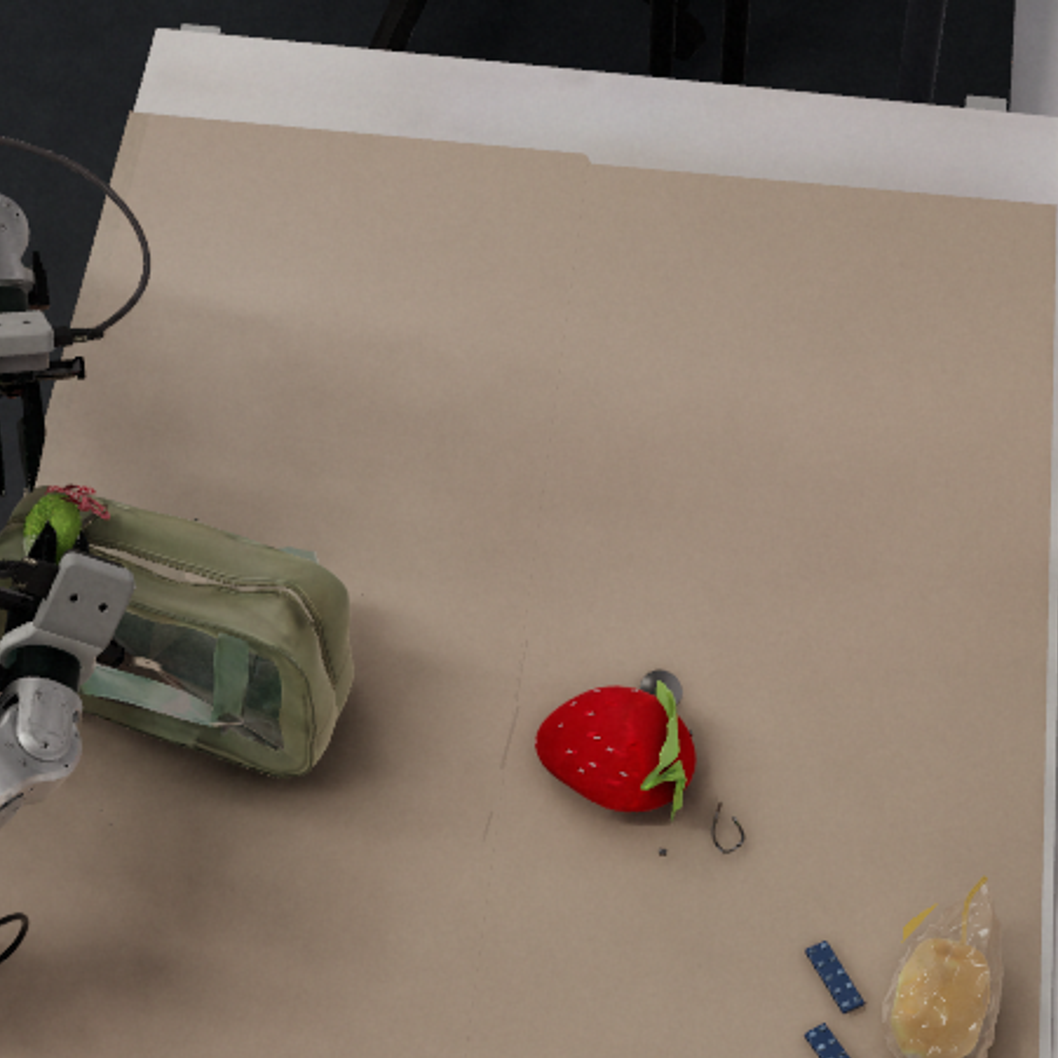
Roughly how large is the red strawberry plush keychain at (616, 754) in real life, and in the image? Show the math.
Actual span ≈ 10.5 cm
Edges: (546, 769), (691, 739)
Span in the image = √((691 - 546)² + (769 - 739)²) = 148 px
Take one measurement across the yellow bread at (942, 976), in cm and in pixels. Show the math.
Actual span ≈ 7.2 cm
Edges: (896, 968), (1001, 987)
Span in the image = √((1001 - 896)² + (987 - 968)²) = 107 px
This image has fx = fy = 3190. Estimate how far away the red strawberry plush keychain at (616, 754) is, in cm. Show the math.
Depth = focal length × actual span / span in the image = 3190 × 10.5 / 148 = 226.3 cm
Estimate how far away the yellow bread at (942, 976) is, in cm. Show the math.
Depth = focal length × actual span / span in the image = 3190 × 7.2 / 107 = 214.7 cm
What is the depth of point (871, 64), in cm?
374.9
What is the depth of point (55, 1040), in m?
2.16
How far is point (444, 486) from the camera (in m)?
2.43
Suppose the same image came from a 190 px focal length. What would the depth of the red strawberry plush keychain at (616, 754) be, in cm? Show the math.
Depth = focal length × actual span / span in the image = 190 × 10.5 / 148 = 13.5 cm
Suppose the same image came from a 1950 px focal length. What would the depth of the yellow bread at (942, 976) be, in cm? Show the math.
Depth = focal length × actual span / span in the image = 1950 × 7.2 / 107 = 131.2 cm
